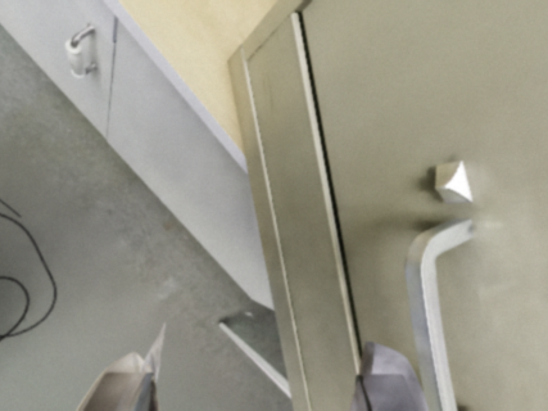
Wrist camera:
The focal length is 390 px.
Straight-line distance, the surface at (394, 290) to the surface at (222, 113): 0.219 m.
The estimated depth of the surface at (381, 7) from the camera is 0.176 m.
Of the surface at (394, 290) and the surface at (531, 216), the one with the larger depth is the surface at (394, 290).
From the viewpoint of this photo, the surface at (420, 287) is 0.144 m away.
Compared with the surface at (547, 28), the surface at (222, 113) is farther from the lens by 0.231 m.
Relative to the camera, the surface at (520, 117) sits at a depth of 0.130 m.
